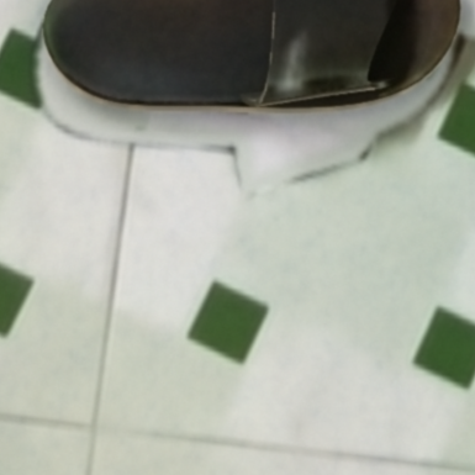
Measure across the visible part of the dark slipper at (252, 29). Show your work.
Actual size ≈ 28.6 cm
Edge pixels: (43, 39), (460, 20)
Size in the image = √((460 − 43)² + (39 − 20)²) = 417 px
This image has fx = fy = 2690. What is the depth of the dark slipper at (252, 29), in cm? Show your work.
Depth = focal length × actual size ÷ size in the image = 2690 × 28.6 ÷ 417 = 184.5 cm
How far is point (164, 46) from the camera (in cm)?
184.3
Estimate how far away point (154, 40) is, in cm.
184.3
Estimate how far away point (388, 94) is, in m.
1.847
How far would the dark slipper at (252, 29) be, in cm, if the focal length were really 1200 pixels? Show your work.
Depth = focal length × actual size ÷ size in the image = 1200 × 28.6 ÷ 417 = 82.3 cm
